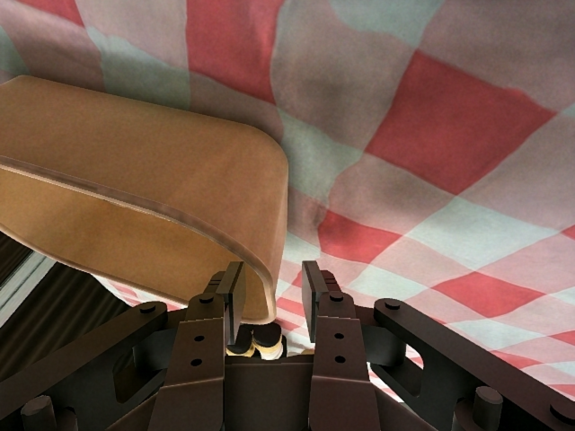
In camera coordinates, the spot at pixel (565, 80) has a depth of 3 inches.
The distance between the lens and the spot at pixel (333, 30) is 3 inches.
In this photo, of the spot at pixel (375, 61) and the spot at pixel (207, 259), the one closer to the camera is the spot at pixel (375, 61).
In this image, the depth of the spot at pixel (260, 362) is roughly 3 inches.
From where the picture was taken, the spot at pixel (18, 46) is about 5 inches away.
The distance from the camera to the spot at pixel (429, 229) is 6 inches.
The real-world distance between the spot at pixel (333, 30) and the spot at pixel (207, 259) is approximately 6 inches.
